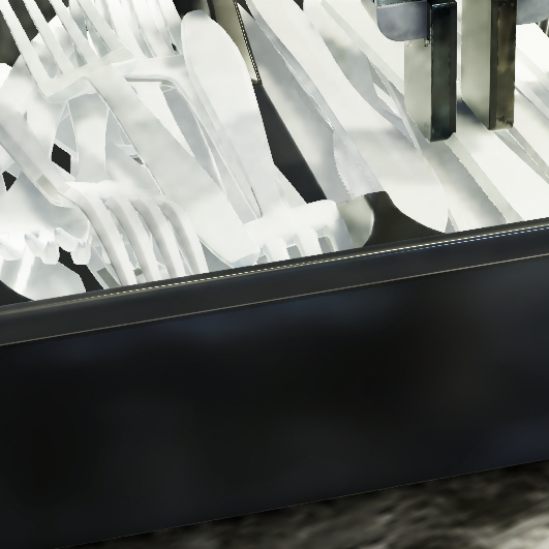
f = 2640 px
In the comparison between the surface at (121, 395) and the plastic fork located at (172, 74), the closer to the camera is the surface at (121, 395).
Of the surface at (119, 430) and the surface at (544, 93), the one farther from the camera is the surface at (544, 93).
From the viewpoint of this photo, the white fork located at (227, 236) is 58 cm away.
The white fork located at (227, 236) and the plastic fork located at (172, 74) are 9 cm apart.
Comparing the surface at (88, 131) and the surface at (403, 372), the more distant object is the surface at (88, 131).
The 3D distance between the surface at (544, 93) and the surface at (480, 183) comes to 6 cm.
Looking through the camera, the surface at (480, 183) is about 61 cm away.
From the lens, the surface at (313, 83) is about 67 cm away.
